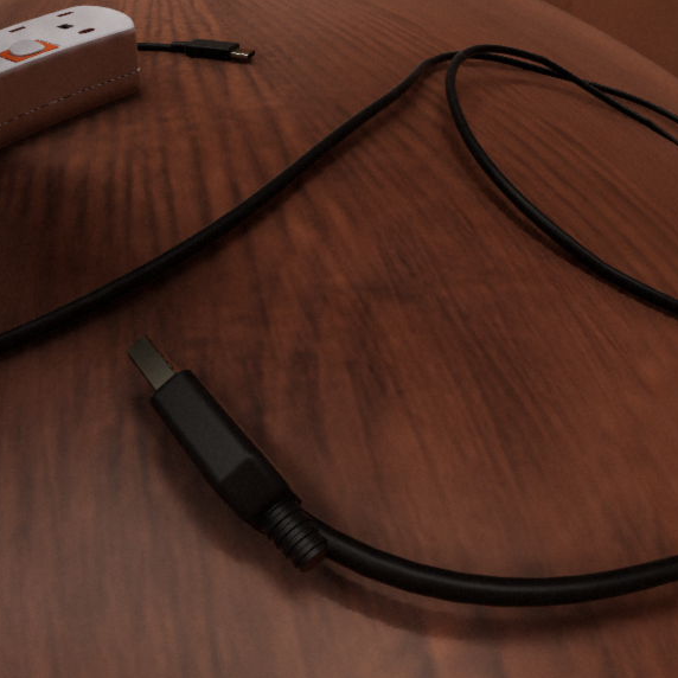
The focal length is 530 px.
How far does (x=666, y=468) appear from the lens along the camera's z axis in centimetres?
9.4

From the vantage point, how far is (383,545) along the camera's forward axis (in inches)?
3.03

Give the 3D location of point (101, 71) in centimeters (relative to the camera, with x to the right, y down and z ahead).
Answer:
(-7.7, -9.3, 15.2)

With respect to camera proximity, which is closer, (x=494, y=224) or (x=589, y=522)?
(x=589, y=522)

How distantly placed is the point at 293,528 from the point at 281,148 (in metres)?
0.119

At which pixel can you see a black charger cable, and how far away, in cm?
(409,582), 6.1 cm

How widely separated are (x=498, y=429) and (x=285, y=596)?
0.160 ft

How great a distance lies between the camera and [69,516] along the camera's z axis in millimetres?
71

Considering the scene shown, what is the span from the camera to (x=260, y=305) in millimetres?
106

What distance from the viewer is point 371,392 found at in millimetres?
96

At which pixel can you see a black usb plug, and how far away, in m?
(223,446), 0.065 m

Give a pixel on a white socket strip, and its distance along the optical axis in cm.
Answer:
[29,71], 13.0 cm

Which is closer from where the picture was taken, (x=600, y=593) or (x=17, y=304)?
(x=600, y=593)

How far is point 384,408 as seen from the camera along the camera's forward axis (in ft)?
0.308

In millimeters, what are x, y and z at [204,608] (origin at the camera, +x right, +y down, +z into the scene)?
(-18, 38, 66)

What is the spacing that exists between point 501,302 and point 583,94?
19.8cm

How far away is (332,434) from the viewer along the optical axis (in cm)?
8.9

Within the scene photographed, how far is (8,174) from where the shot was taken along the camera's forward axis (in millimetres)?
130

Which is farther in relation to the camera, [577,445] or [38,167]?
[38,167]

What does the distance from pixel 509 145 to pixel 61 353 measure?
160 millimetres
